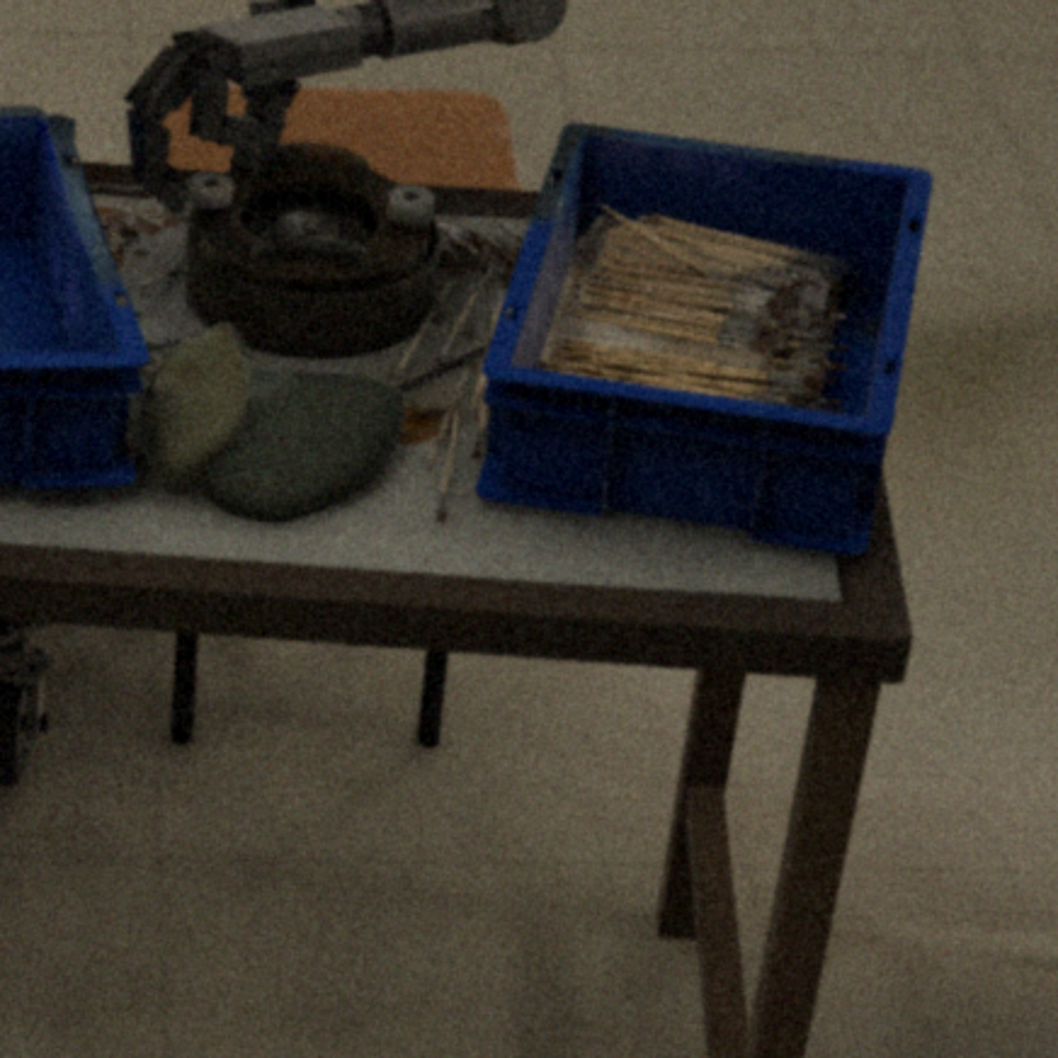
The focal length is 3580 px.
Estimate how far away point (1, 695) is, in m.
3.57
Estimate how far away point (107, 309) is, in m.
2.66
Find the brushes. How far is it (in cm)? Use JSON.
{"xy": [724, 345], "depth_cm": 279.6}
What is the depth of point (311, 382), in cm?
275.3
